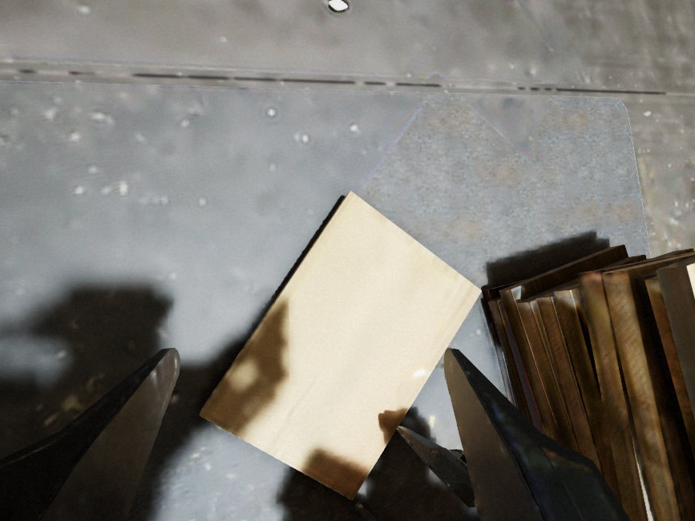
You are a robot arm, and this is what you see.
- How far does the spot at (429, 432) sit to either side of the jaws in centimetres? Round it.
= 7 right
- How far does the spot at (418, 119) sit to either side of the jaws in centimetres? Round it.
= 7 right
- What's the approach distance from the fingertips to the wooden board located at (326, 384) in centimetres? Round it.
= 10
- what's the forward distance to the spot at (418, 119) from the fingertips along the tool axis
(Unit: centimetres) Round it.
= 24
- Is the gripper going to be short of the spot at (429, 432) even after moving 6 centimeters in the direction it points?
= Yes
